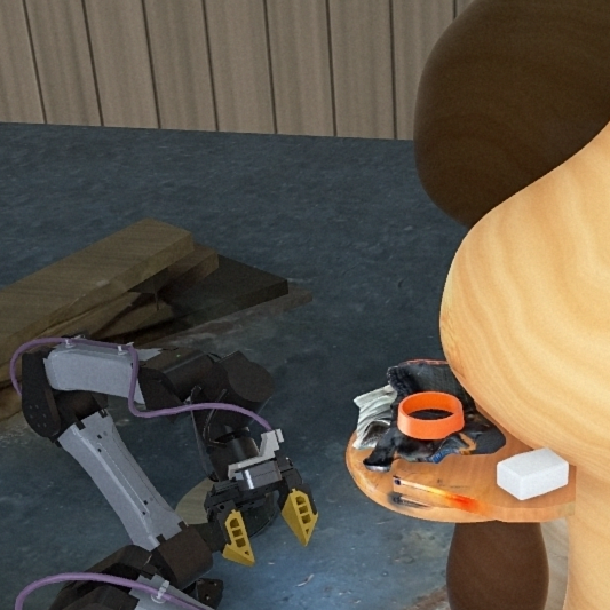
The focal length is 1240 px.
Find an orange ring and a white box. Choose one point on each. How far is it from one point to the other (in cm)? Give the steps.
Orange ring: at (437, 430), depth ≈ 121.3 cm
White box: at (554, 470), depth ≈ 117.8 cm
Offset in the image plane ≈ 11.9 cm
Depth offset = 121.3 − 117.8 = 3.5 cm
Distance = √(offset in the image plane² + depth offset²) = √(11.9² + 3.5²) = 12.4 cm
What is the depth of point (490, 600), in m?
1.325
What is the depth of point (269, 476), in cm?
137.8
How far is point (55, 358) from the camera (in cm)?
156.9
